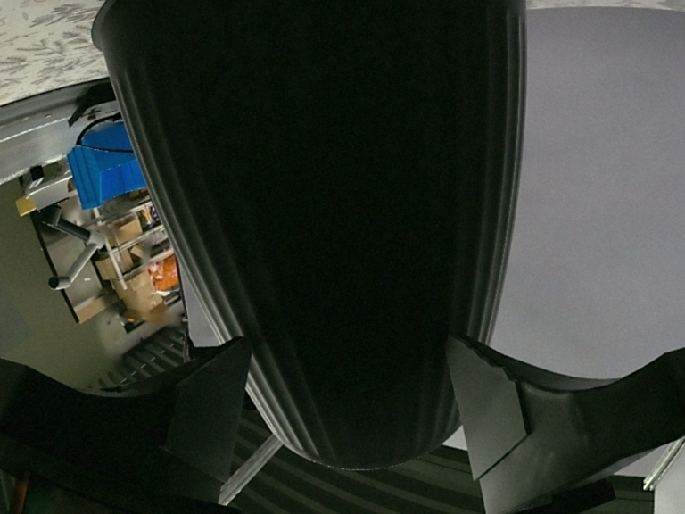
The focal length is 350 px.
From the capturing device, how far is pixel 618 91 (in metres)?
0.333

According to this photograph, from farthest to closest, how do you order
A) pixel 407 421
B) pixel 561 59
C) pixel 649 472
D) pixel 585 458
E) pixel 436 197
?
pixel 649 472 → pixel 561 59 → pixel 407 421 → pixel 436 197 → pixel 585 458

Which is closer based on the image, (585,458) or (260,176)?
(585,458)

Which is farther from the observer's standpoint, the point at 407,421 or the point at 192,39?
the point at 407,421

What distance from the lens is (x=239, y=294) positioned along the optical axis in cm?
13.6

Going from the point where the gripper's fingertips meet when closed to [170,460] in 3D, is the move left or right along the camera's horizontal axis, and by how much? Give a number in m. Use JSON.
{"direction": "left", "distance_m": 0.050}

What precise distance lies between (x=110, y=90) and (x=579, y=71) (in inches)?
22.58

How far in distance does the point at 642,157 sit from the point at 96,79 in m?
0.667

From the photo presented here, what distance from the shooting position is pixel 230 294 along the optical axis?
138mm

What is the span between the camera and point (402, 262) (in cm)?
12.1

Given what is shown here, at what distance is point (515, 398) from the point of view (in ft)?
0.265

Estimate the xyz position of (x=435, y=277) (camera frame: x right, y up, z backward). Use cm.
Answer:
(3.5, -0.8, -12.9)

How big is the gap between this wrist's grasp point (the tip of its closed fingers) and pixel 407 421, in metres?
0.075

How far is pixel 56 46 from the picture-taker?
143 mm

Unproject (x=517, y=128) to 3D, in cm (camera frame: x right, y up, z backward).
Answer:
(7.3, 5.4, -12.6)

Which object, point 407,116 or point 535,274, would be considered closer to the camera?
point 407,116

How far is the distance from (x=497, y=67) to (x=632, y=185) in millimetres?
455

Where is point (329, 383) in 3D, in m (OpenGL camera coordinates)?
(-0.006, -0.058, -0.153)

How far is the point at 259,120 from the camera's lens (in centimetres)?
9.3

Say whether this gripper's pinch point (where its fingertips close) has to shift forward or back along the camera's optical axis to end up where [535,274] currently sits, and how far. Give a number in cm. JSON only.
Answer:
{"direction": "forward", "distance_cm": 37.8}

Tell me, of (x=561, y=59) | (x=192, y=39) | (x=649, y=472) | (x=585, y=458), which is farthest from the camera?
(x=649, y=472)

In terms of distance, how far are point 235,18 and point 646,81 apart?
0.521 meters

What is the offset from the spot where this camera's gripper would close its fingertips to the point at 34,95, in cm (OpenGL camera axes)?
(-27.6, 17.4, -5.9)

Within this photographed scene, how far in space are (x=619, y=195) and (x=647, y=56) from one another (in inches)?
8.20

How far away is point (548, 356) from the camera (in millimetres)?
564

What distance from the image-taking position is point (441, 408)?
0.182 m

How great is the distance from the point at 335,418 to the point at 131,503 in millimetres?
158
